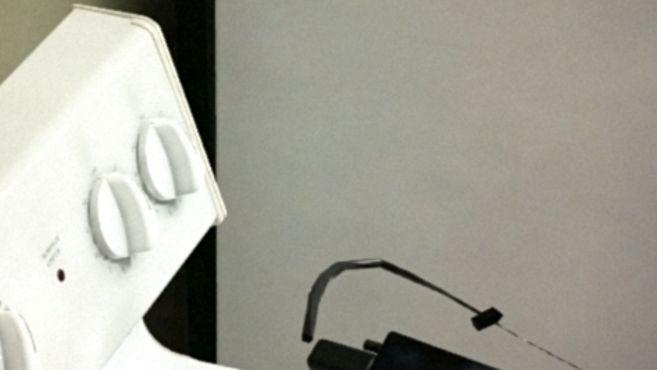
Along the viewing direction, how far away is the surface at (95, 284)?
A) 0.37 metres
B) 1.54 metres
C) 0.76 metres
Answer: B
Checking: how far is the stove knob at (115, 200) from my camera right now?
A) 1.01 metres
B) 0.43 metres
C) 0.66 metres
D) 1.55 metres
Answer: D
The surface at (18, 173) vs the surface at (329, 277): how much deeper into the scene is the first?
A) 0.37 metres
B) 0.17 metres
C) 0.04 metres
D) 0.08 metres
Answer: A
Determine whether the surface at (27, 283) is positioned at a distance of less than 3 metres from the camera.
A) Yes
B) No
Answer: A
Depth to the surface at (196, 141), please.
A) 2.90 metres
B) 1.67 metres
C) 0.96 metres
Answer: B
